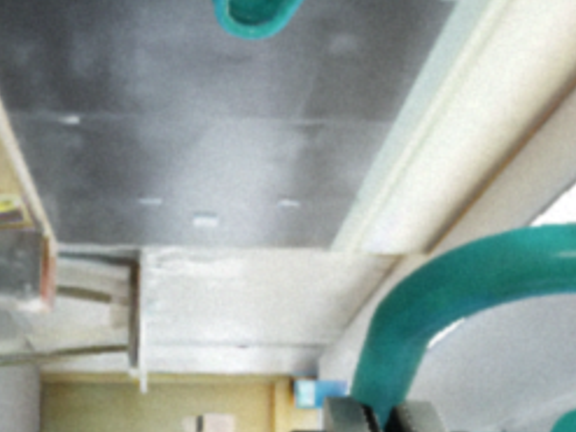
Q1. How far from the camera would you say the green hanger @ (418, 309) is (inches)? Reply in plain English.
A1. The estimated depth of the green hanger @ (418, 309) from the camera is 5.3 inches.

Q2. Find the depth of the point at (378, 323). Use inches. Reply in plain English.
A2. From the viewpoint of this photo, the point at (378, 323) is 5.6 inches away.

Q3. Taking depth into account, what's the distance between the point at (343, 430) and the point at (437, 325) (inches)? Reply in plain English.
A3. The real-world distance between the point at (343, 430) and the point at (437, 325) is approximately 0.9 inches.

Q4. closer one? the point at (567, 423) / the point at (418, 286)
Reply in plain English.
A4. Weighing the point at (567, 423) against the point at (418, 286) for camera distance, the nearer is the point at (418, 286).

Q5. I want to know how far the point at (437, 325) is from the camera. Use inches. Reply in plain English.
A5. Looking through the camera, the point at (437, 325) is about 5.4 inches away.

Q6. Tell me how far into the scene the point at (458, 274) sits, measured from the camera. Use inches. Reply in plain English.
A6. The image puts the point at (458, 274) at a depth of 5.2 inches.

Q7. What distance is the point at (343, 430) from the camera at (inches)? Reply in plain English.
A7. The point at (343, 430) lies at roughly 5.8 inches from the camera.

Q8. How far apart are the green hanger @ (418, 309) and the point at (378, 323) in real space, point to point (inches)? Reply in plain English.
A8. The green hanger @ (418, 309) and the point at (378, 323) are 0.3 inches apart.

